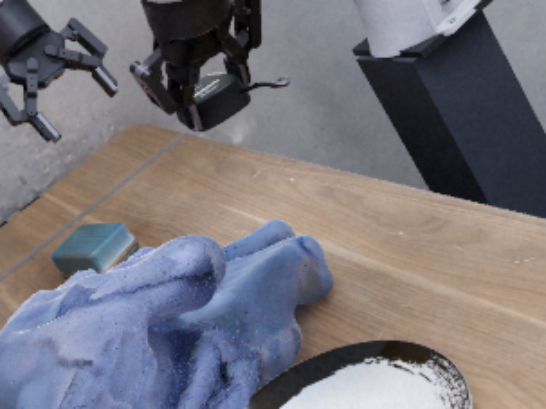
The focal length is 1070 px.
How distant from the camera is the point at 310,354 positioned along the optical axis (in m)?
1.049

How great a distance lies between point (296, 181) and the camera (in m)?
1.387

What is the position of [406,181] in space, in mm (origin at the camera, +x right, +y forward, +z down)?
(269, 2234, -49)

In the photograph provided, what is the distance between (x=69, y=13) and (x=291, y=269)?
0.946 meters

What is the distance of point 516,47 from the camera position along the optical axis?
2.308 meters

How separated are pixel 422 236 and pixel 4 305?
2.277ft

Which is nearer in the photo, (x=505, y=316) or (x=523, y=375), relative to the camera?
(x=523, y=375)

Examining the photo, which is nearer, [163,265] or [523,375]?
[523,375]

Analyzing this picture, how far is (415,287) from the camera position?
3.459 ft

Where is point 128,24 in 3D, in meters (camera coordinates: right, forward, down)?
(-0.259, 1.909, -0.325)

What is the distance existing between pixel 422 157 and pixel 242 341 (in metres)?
0.742

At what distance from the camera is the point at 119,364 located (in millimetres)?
935

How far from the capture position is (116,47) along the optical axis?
1.905m

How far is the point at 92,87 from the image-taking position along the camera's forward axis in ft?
6.222

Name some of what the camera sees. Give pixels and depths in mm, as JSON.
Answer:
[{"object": "dark grey rounded case", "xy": [213, 90], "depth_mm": 994}, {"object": "crumpled blue cloth", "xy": [81, 350], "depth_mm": 931}, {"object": "teal ribbed case", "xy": [105, 238], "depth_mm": 1416}]

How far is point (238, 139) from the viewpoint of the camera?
2.046m

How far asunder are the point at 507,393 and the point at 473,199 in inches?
31.78
